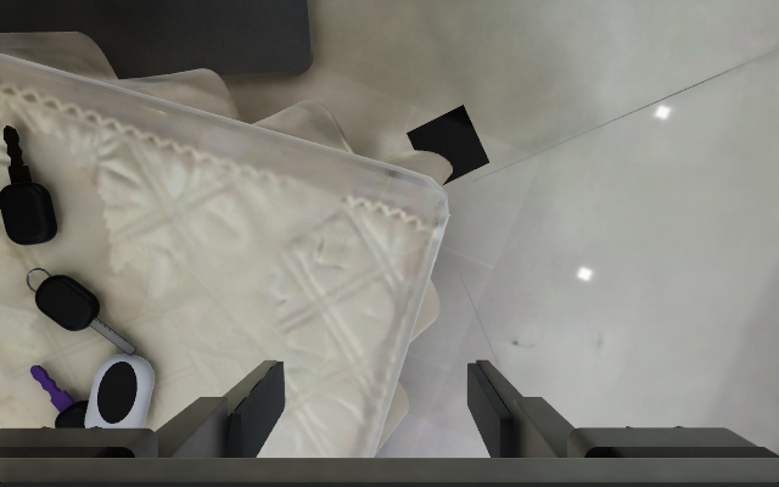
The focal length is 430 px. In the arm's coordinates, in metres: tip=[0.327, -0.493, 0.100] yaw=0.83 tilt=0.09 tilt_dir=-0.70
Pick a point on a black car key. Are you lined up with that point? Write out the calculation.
Black car key: pixel (21, 214)
Spot straight below the gripper: (381, 295)
Error right in the image ≈ -0.204 m
Error up in the image ≈ 0.049 m
Image right, in the arm's axes = (cos(yaw), sin(yaw)) = (cos(0.83), sin(0.83)) = (0.675, 0.738)
Image up, in the arm's axes = (-sin(yaw), cos(yaw)) = (-0.738, 0.675)
Move = error right × image right + error up × image up = -0.204 × (0.675, 0.738) + 0.049 × (-0.738, 0.675) = (-0.174, -0.117) m
Goal = tip + move = (0.327, -0.493) + (-0.174, -0.117) = (0.153, -0.610) m
Length of the move = √((-0.174)² + (-0.117)²) = 0.210 m
Lined up (within 0.02 m)? 0.210 ≥ 0.02, so no
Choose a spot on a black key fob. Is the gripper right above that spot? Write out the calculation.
Black key fob: pixel (71, 301)
Spot straight below the gripper: (381, 295)
Error right in the image ≈ -0.180 m
Error up in the image ≈ 0.000 m
Image right, in the arm's axes = (cos(yaw), sin(yaw)) = (cos(0.83), sin(0.83)) = (0.675, 0.738)
Image up, in the arm's axes = (-sin(yaw), cos(yaw)) = (-0.738, 0.675)
Move = error right × image right + error up × image up = -0.180 × (0.675, 0.738) + 0.000 × (-0.738, 0.675) = (-0.121, -0.133) m
Goal = tip + move = (0.327, -0.493) + (-0.121, -0.133) = (0.206, -0.626) m
Length of the move = √((-0.121)² + (-0.133)²) = 0.180 m
Lined up (within 0.02 m)? 0.180 ≥ 0.02, so no
